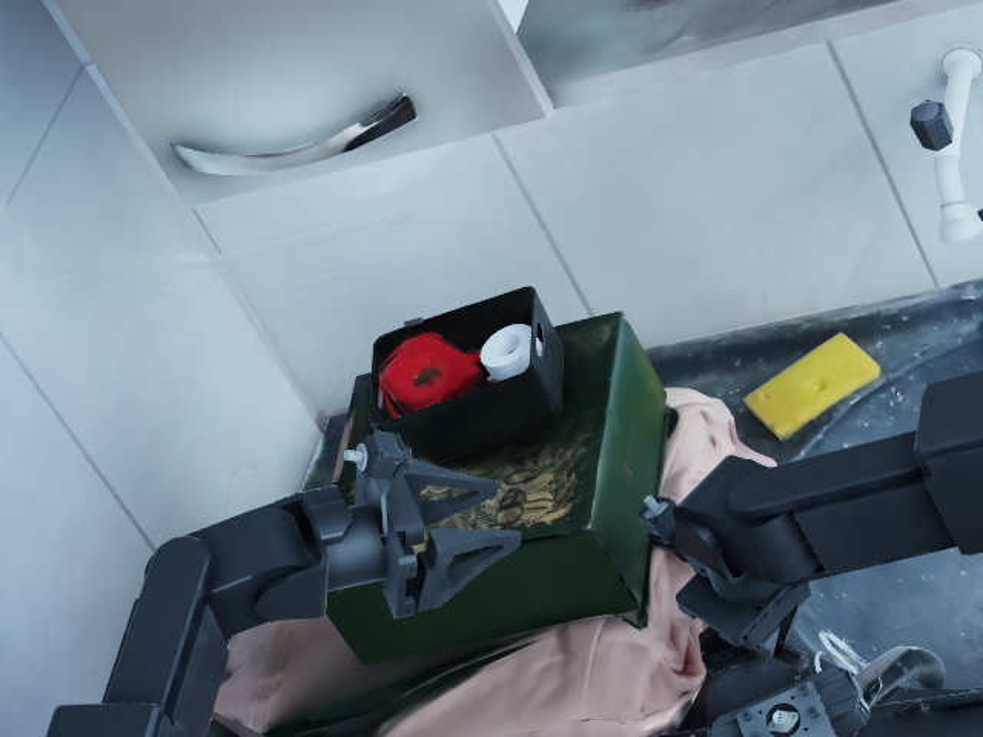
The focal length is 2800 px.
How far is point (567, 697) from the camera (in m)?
2.21
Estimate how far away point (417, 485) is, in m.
2.04
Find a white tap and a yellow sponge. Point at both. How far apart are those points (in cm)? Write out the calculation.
White tap: pixel (939, 128), depth ≈ 223.6 cm
Yellow sponge: pixel (805, 395), depth ≈ 249.9 cm
Difference across the image ≈ 22.9 cm
Depth difference = 249.9 − 223.6 = 26.3 cm
Total distance = √(difference across the image² + depth difference²) = √(22.9² + 26.3²) = 34.9 cm
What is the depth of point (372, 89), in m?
2.12
